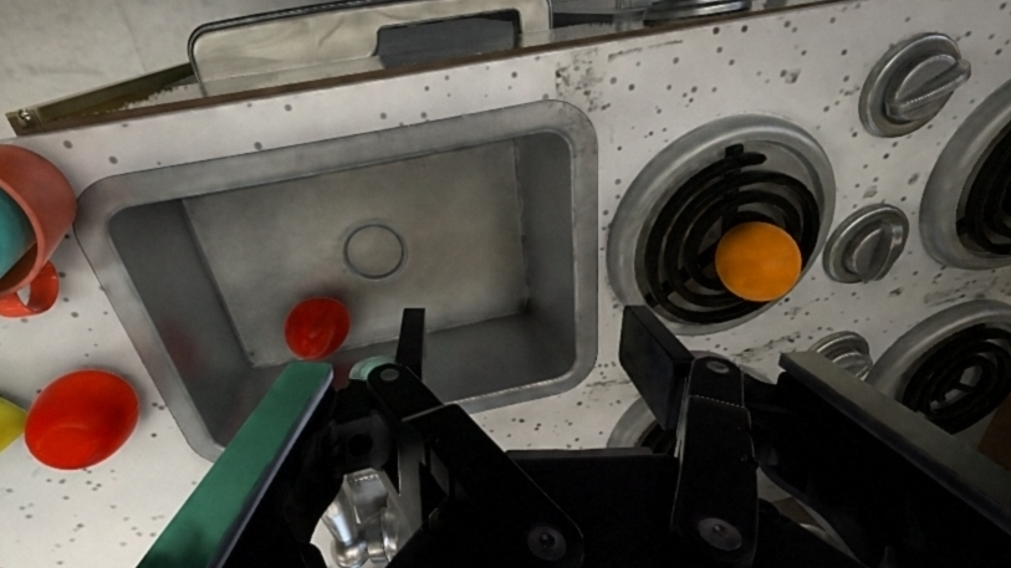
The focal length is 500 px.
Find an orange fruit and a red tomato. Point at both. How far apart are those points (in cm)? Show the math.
Orange fruit: at (762, 256), depth: about 24.7 cm
Red tomato: at (87, 402), depth: about 24.3 cm
Offset in the image plane: about 33.5 cm
Depth offset = 24.7 - 24.3 = 0.4 cm
Distance = sqrt(offset in the image plane^2 + depth offset^2) = sqrt(33.5^2 + 0.4^2) = 33.5 cm
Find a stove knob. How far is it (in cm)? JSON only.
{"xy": [913, 98], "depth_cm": 25.6}
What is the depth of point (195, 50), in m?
0.32
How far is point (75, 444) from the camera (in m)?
0.24
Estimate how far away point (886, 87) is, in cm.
26.4
